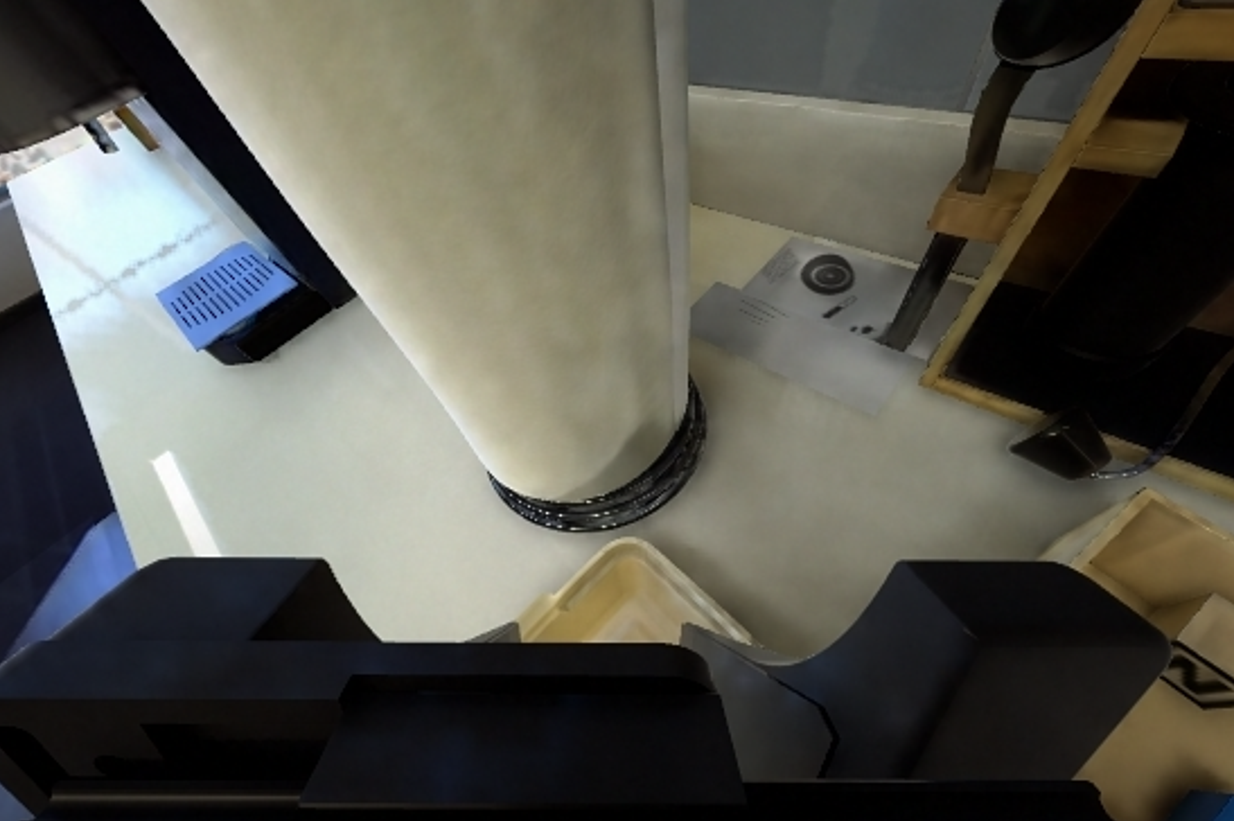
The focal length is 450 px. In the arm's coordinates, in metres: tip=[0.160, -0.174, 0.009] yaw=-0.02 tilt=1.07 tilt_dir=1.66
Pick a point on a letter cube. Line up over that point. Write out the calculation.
Letter cube: at (1212, 664)
Going straight down, the gripper lands at: (635, 669)
Gap right in the picture ≈ 0.228 m
Gap up in the picture ≈ -0.003 m
Picture right, in the arm's axes = (cos(yaw), sin(yaw)) = (cos(-0.02), sin(-0.02)) = (1.000, -0.020)
Picture up, in the arm's axes = (-sin(yaw), cos(yaw)) = (0.020, 1.000)
Move = gap right · picture right + gap up · picture up = 0.228 · (1.000, -0.020) + (-0.003) · (0.020, 1.000) = (0.228, -0.008) m
New position = tip + move = (0.160, -0.174) + (0.228, -0.008) = (0.388, -0.182) m
Distance to move = √(0.228² + (-0.008)²) = 0.228 m
Lined up before the move (within 0.02 m)? 0.228 ≥ 0.02, so no
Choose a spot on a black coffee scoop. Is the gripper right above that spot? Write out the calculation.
Black coffee scoop: at (1054, 12)
Going straight down, the gripper lands at: (635, 669)
Gap right in the picture ≈ 0.185 m
Gap up in the picture ≈ 0.192 m
Picture right, in the arm's axes = (cos(yaw), sin(yaw)) = (cos(-0.02), sin(-0.02)) = (1.000, -0.020)
Picture up, in the arm's axes = (-sin(yaw), cos(yaw)) = (0.020, 1.000)
Move = gap right · picture right + gap up · picture up = 0.185 · (1.000, -0.020) + 0.192 · (0.020, 1.000) = (0.189, 0.188) m
New position = tip + move = (0.160, -0.174) + (0.189, 0.188) = (0.349, 0.014) m
Distance to move = √(0.189² + 0.188²) = 0.267 m
Lined up (within 0.02 m)? 0.267 ≥ 0.02, so no
